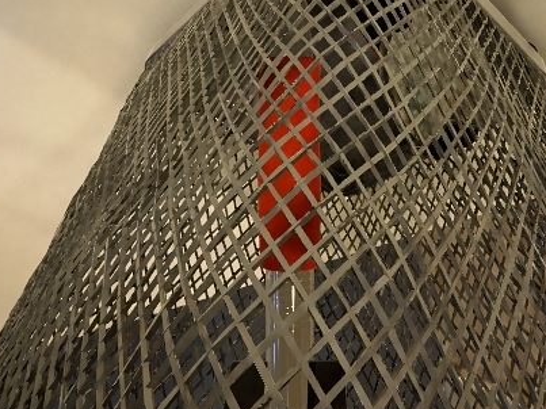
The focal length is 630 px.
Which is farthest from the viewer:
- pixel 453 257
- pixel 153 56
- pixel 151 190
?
pixel 153 56

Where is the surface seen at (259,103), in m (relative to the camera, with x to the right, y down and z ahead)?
(-0.002, -0.012, 0.077)

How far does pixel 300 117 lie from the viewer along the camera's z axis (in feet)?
0.363

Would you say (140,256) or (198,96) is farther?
(198,96)

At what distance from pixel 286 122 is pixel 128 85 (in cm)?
10.6

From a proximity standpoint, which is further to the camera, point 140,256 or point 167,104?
point 167,104

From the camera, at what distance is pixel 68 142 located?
191 mm

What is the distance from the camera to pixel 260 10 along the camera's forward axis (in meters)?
0.101

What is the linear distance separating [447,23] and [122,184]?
5.9 centimetres

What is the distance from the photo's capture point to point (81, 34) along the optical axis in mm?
154

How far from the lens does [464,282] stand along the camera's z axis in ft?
0.212

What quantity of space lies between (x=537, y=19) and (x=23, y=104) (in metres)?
0.135

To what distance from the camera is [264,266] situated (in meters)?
0.115

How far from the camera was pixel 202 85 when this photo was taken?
0.320ft

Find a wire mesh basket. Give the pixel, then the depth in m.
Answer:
(218, 79), 0.094 m

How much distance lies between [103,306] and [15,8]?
106 mm

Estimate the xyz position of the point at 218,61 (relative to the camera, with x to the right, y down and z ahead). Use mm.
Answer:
(-8, -23, 100)

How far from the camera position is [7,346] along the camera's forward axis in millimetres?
93
